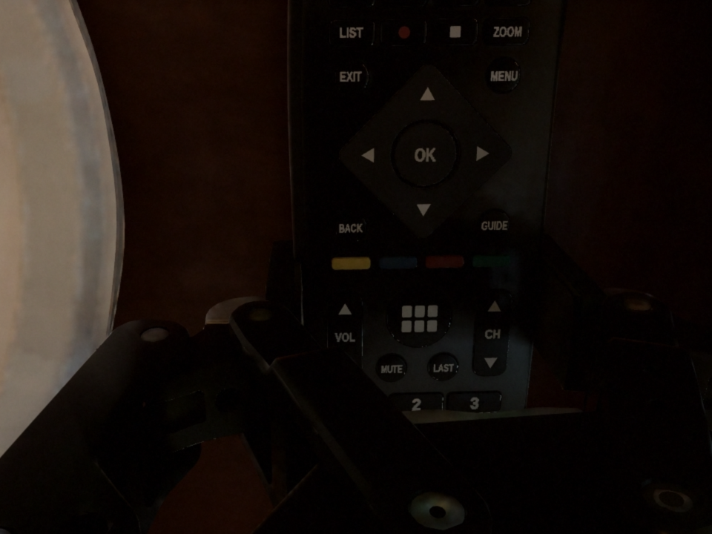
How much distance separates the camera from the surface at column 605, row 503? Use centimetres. 8.0 centimetres or so.
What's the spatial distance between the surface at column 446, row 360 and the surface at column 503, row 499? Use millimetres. Approximately 73 millimetres.
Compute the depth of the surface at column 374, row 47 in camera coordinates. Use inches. It's 5.3 inches away.
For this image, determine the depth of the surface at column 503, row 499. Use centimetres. About 8.2 centimetres.
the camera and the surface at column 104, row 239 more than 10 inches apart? no
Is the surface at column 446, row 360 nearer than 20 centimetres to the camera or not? yes
